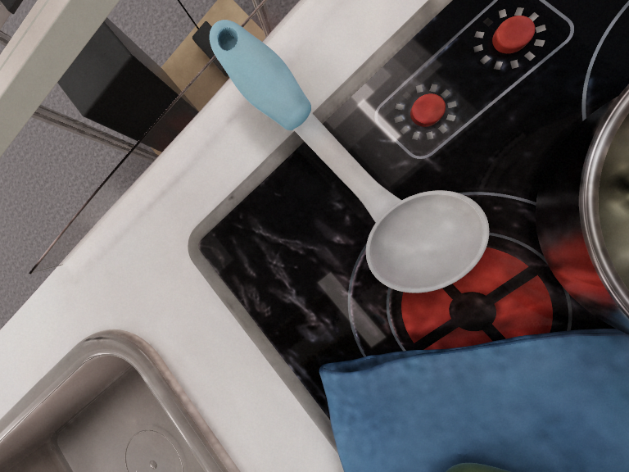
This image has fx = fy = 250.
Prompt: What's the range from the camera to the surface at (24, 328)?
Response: 13.2 cm.

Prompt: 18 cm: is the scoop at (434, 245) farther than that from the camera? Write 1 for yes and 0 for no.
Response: 0

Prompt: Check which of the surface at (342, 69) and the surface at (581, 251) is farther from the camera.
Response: The surface at (342, 69).

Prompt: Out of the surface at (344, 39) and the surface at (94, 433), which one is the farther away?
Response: The surface at (94, 433).

